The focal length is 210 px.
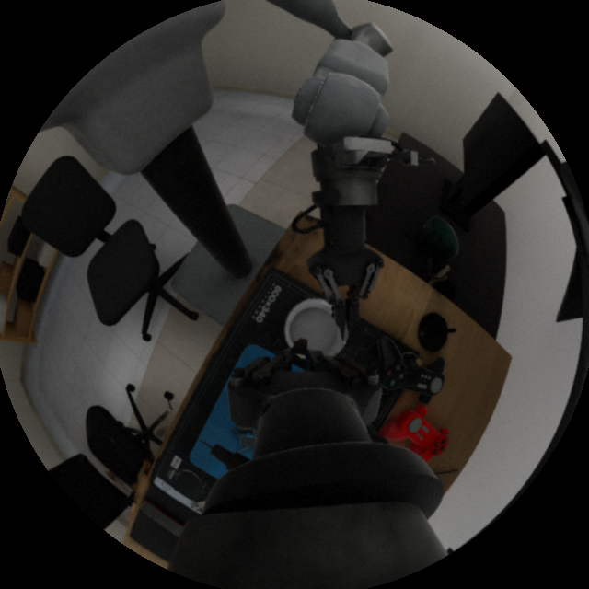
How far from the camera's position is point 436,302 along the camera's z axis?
37.3 centimetres

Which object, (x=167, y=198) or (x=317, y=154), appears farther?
(x=167, y=198)

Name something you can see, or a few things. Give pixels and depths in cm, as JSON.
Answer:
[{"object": "black game controller", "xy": [404, 375], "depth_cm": 29.8}, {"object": "round black stand", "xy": [437, 339], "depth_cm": 34.6}, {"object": "black printed work mat", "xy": [269, 321], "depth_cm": 35.6}]

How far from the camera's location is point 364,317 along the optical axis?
0.36 meters

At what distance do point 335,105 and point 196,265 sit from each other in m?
0.98

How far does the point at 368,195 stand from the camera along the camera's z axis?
0.589ft

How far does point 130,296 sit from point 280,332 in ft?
2.58

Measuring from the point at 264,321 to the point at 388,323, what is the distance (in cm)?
22.9

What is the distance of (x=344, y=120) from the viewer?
138 mm

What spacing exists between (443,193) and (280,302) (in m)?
0.66

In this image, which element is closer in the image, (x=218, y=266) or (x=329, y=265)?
(x=329, y=265)

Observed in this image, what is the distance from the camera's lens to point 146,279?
28.97 inches

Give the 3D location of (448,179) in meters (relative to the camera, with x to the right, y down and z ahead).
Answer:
(0.596, -0.446, 0.565)

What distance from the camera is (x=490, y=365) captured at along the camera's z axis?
13.56 inches

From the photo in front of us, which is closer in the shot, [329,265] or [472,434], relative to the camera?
[329,265]

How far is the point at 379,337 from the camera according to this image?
1.164 feet

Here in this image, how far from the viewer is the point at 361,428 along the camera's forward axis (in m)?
0.06

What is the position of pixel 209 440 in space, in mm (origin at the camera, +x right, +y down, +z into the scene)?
(-160, 275, 304)
